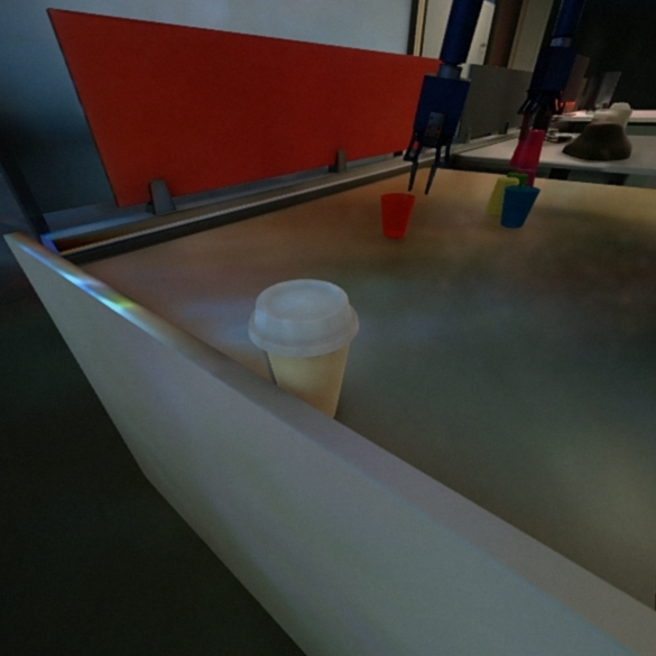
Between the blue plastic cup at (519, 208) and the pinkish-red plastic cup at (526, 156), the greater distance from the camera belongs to the pinkish-red plastic cup.
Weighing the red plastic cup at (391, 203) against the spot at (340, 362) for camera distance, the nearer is the spot at (340, 362).
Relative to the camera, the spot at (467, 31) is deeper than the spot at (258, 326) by 33.1 cm.
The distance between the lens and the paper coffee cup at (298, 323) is 25.6 cm.
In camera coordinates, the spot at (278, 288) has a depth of 30.8 cm.
